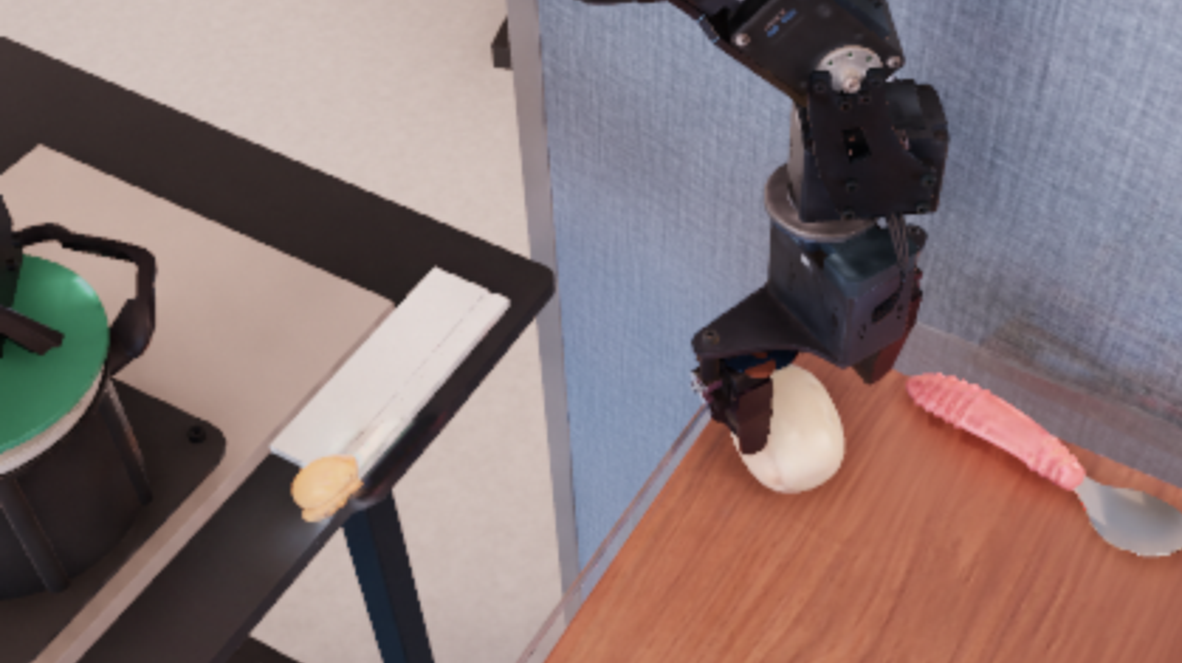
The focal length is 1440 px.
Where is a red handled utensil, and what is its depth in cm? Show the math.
Pixel: (966, 407)
Edge pixels: (908, 378), (1181, 550)
Apparent size = √((1181 - 908)² + (550 - 378)²) = 323 px
Physical size ≈ 13.0 cm
Distance = focal length · physical size / apparent size = 1440 · 13.0 / 323 = 58.0 cm
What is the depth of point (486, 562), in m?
1.40
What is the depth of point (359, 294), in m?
0.63
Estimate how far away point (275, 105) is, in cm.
179.9
